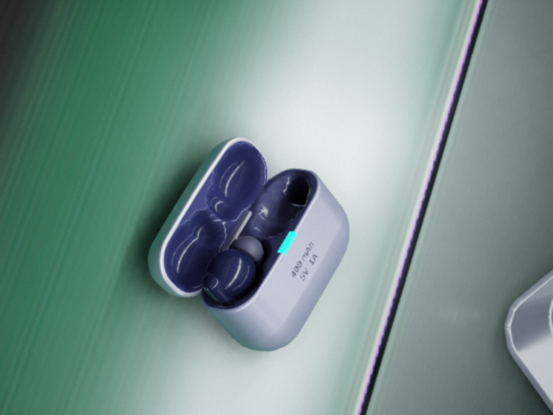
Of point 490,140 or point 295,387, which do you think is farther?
point 490,140

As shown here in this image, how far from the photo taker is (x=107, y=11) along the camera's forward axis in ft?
2.292

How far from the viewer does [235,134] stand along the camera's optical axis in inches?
27.78

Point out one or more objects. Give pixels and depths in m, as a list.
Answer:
- earbud case (293, 262): 0.669 m

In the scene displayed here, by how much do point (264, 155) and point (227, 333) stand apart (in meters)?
0.060

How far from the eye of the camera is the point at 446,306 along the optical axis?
0.716 m

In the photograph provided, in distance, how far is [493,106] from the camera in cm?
74.4

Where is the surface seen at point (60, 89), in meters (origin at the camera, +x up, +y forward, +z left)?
(0.038, 0.685, 0.071)

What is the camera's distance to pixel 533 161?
2.442 ft

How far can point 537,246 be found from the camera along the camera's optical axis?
2.415 ft

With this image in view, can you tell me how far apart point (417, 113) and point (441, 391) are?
9.9 cm

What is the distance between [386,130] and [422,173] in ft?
0.065

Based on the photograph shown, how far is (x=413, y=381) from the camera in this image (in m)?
0.704

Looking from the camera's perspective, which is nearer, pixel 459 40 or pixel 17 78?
pixel 17 78

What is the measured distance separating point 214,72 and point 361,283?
0.087 m

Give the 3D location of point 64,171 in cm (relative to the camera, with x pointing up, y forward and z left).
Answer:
(1.2, 67.8, 6.9)

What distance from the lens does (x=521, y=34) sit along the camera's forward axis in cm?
75.6
